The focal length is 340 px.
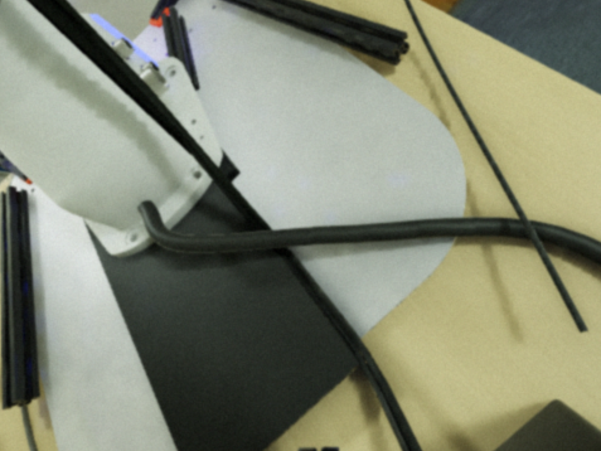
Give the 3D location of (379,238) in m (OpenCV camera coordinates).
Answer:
(0.054, 0.008, 0.225)

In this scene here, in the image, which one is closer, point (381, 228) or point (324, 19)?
point (381, 228)

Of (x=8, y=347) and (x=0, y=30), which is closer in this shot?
(x=0, y=30)

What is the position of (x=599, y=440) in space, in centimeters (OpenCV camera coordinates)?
(11.2, 8.0, 12.4)

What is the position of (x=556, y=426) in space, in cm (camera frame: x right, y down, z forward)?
(12.2, 9.5, 15.8)

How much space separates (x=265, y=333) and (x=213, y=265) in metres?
0.072

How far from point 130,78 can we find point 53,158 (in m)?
0.097

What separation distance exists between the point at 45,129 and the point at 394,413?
1.003 feet

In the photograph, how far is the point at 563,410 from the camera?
16.6 cm

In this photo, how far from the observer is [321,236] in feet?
0.758

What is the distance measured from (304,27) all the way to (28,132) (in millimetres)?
248

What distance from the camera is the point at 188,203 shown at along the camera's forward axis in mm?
299

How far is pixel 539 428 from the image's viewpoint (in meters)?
0.170

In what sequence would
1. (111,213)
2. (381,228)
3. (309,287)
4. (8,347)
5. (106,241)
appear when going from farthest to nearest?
(8,347) > (106,241) > (111,213) > (309,287) > (381,228)

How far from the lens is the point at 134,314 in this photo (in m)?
0.301

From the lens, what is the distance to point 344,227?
230 millimetres

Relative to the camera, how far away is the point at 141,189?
0.287 m

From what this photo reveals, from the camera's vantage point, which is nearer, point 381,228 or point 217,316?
point 381,228

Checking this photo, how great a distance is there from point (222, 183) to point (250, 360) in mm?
128

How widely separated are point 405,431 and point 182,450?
159 millimetres

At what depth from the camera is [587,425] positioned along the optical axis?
13.9 centimetres

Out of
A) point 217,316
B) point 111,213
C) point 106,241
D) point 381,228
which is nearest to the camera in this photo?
point 381,228

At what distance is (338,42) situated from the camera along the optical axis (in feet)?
0.995
